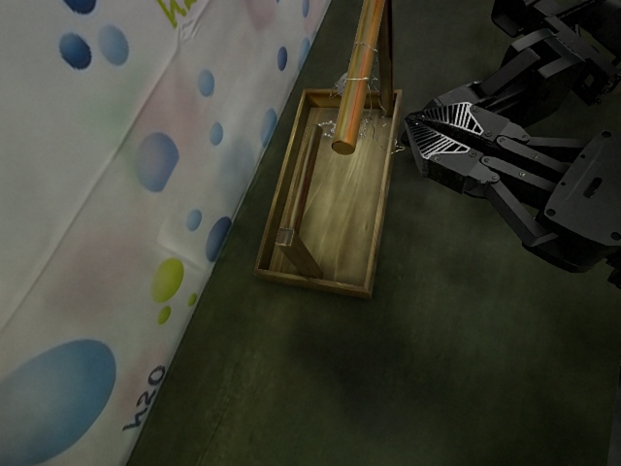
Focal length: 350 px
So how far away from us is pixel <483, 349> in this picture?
403 mm
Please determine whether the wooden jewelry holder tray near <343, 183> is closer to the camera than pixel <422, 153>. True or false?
false
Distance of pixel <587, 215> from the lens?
217 mm
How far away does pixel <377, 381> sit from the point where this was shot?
415 mm
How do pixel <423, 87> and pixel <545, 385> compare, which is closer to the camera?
pixel <545, 385>
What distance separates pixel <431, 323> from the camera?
425 mm
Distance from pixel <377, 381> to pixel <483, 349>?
126 mm
